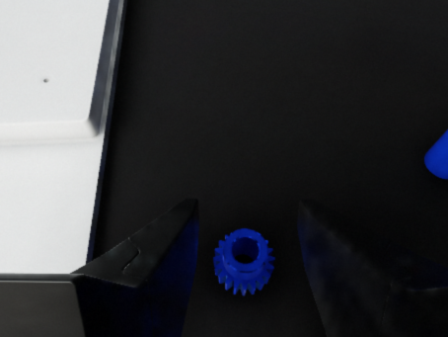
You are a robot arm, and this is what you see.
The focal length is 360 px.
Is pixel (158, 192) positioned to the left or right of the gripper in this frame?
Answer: Left
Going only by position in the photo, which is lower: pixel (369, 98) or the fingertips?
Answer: The fingertips
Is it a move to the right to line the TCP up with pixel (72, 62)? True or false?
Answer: False
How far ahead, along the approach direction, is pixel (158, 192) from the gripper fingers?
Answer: Approx. 4.0 centimetres
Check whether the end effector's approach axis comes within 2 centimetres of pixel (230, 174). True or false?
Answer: True
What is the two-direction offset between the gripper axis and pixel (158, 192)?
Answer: 3.6 centimetres left, 1.2 centimetres down
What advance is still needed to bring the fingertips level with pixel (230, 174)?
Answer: Approx. 4.7 centimetres
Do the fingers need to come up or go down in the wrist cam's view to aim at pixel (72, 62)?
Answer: Up
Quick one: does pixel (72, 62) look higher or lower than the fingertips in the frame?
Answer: Higher
